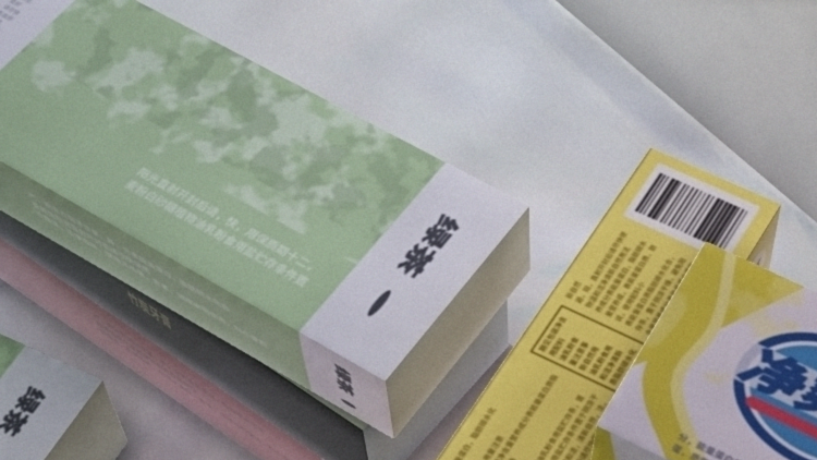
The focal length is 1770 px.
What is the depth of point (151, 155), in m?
0.517
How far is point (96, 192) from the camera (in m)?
0.510
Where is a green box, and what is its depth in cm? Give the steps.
Location: (375, 266)
Edges: (165, 306), (295, 83)
Apparent size = √((295 - 165)² + (306 - 83)²) = 258 px
Physical size ≈ 7.7 cm
Distance from the camera = focal length · physical size / apparent size = 1770 · 7.7 / 258 = 52.8 cm
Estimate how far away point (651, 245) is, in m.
0.491
